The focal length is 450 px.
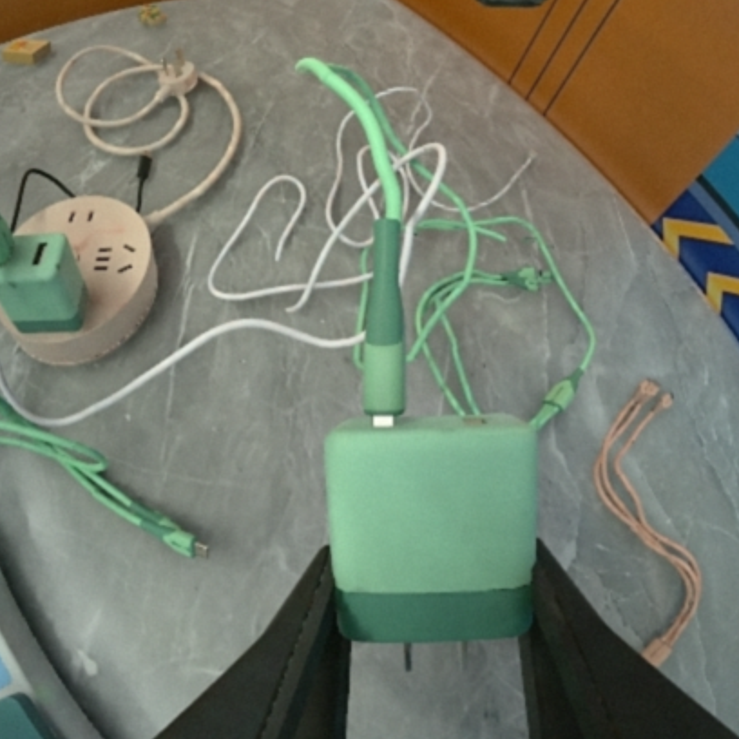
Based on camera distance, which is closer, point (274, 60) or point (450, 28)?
point (274, 60)

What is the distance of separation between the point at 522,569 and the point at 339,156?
1.059 feet

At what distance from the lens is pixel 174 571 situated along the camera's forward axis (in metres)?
0.187

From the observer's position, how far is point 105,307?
0.660 ft

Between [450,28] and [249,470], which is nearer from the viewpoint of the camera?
[249,470]

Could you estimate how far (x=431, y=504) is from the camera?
0.258 feet

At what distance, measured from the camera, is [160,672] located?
0.163 metres

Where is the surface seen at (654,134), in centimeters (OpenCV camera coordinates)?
(31.4, -26.0, 38.5)

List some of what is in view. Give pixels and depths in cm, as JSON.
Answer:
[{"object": "round pink power strip", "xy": [116, 243], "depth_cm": 21.7}, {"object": "green plug", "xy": [451, 562], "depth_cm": 7.8}, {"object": "orange charging cable", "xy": [660, 649], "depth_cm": 19.9}, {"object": "green charging cable", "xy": [549, 408], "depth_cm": 25.5}]

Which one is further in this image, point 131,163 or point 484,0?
point 131,163

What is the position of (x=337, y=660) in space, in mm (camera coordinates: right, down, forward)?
(-8, 62, 84)

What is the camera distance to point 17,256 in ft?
0.498

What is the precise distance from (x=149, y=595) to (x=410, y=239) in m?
0.197

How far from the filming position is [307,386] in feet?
0.798

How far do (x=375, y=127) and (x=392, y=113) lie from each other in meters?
0.337

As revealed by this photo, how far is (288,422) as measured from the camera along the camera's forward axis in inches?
9.14

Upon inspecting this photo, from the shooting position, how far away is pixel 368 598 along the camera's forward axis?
0.080 m

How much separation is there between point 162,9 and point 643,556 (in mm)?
738
